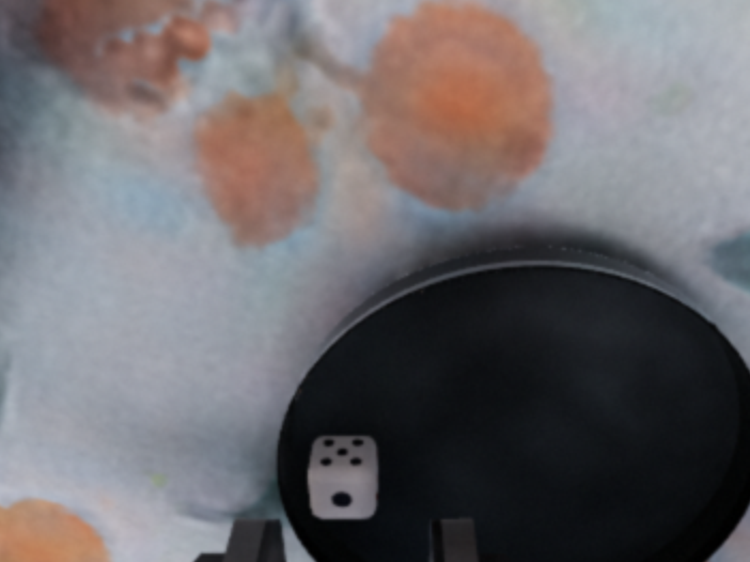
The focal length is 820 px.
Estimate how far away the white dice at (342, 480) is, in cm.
14.0
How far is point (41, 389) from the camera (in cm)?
14.9
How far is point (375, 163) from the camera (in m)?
0.124
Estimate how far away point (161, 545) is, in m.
0.172
